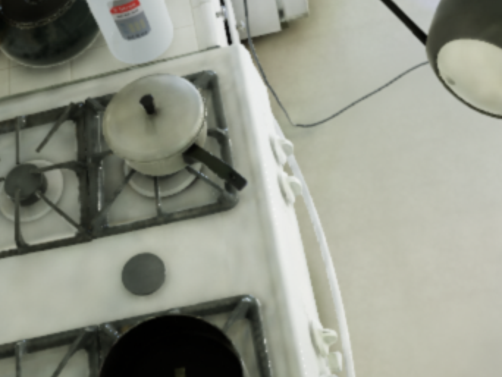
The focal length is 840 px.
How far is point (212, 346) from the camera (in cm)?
111.1
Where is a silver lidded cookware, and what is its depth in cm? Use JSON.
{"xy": [157, 112], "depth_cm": 124.5}
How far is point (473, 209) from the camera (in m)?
2.153
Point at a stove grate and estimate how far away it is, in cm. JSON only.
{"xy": [94, 160], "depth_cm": 133.7}
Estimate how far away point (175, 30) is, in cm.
145.6
